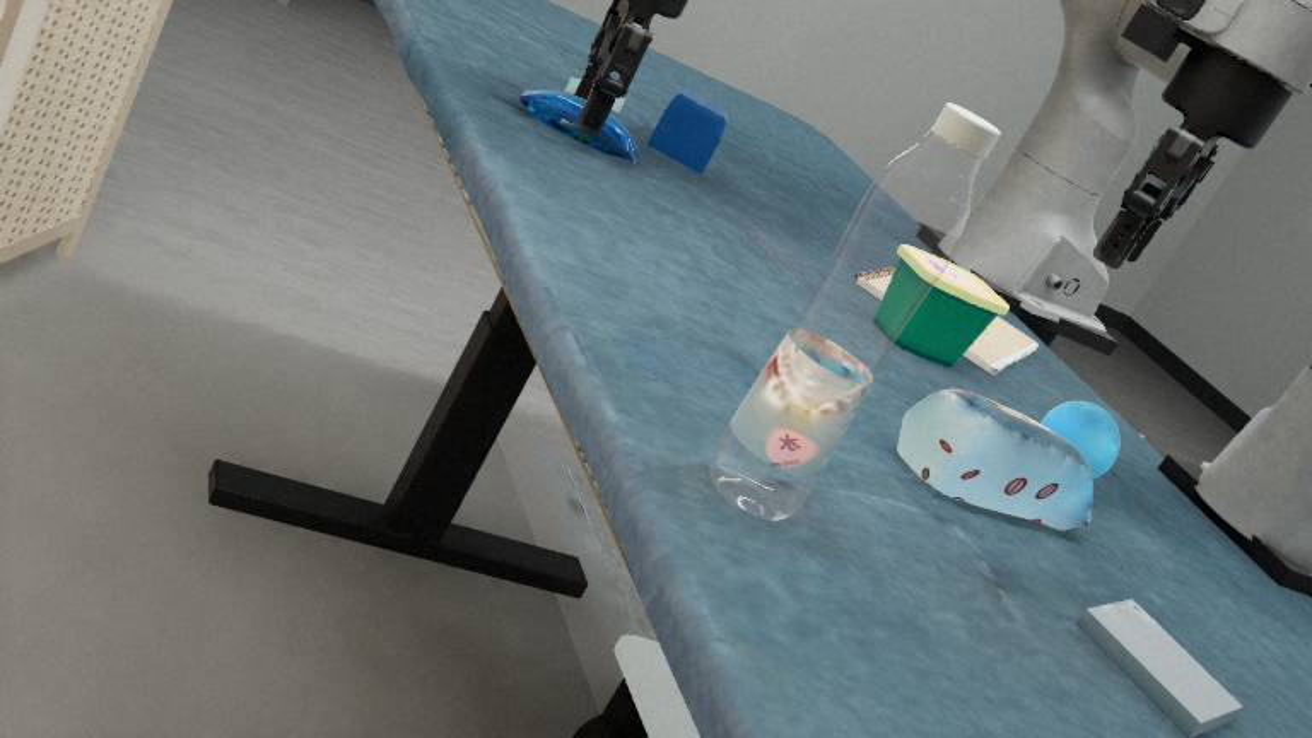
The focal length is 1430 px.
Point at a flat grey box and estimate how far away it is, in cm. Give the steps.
Pixel: (1176, 679)
Edge pixels: (1099, 606), (1218, 725)
Span in pixels = √((1218 - 1099)² + (725 - 606)²) = 168 px
Real span ≈ 9.4 cm
Depth = focal length · real span / span in pixels = 1430 · 9.4 / 168 = 80.0 cm
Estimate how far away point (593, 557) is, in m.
2.235
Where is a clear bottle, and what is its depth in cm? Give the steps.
Pixel: (817, 352)
Edge pixels: (741, 508), (975, 115)
Span in pixels = √((975 - 741)² + (508 - 115)²) = 457 px
Real span ≈ 23.1 cm
Depth = focal length · real span / span in pixels = 1430 · 23.1 / 457 = 72.3 cm
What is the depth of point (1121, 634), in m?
0.840
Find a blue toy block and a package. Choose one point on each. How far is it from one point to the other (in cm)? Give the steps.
Blue toy block: at (696, 120), depth ≈ 139.1 cm
Package: at (1027, 458), depth ≈ 93.5 cm
Offset in the image plane ≈ 36.4 cm
Depth offset = 139.1 - 93.5 = 45.6 cm
Straight-line distance = √(offset in the image plane² + depth offset²) = √(36.4² + 45.6²) = 58.3 cm
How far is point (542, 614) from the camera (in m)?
2.021
